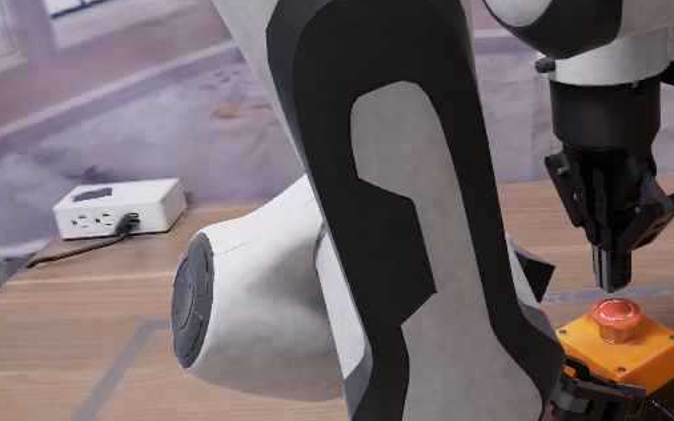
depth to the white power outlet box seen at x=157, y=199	106.8 cm
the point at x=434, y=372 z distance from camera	32.4 cm
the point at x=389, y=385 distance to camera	33.1 cm
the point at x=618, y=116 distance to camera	50.6 cm
